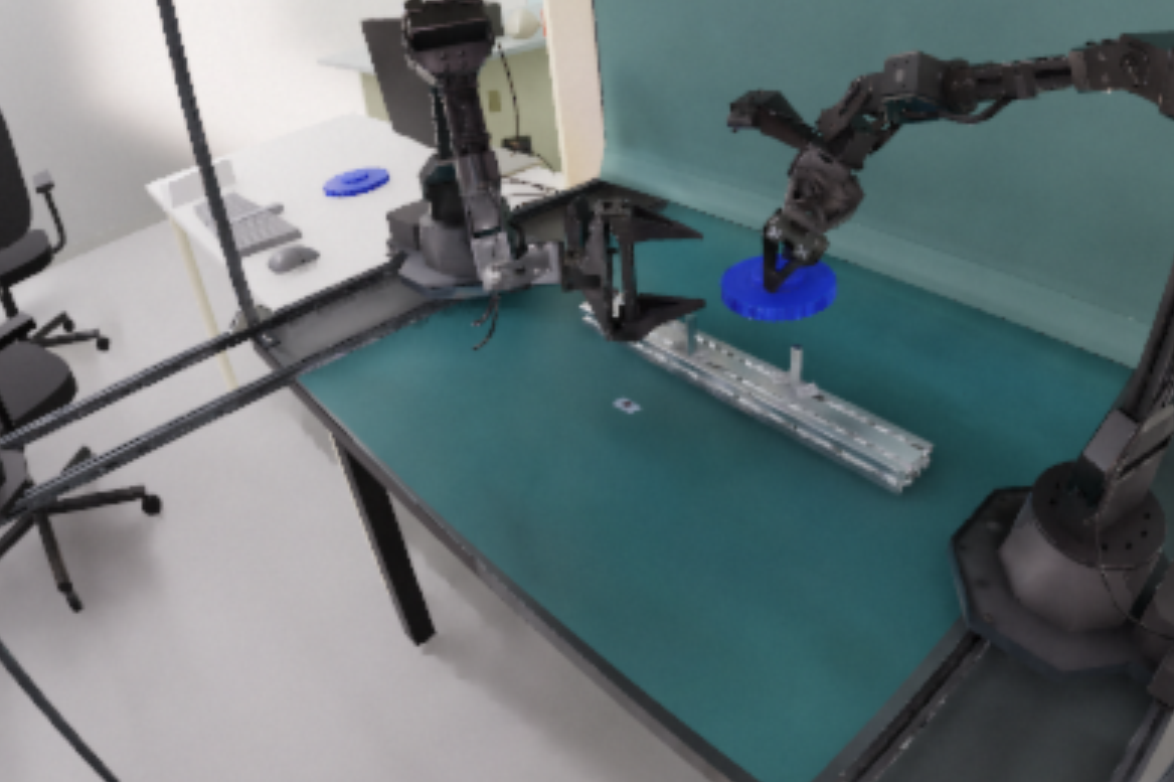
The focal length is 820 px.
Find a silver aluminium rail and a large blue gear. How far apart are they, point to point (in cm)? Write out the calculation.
Silver aluminium rail: at (810, 421), depth ≈ 83.3 cm
Large blue gear: at (743, 297), depth ≈ 81.8 cm
Difference across the image ≈ 14.8 cm
Depth difference = 83.3 - 81.8 = 1.5 cm
Total distance = √(difference across the image² + depth difference²) = √(14.8² + 1.5²) = 14.9 cm
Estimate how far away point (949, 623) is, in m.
0.619
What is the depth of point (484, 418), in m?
0.948
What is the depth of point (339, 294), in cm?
125.9
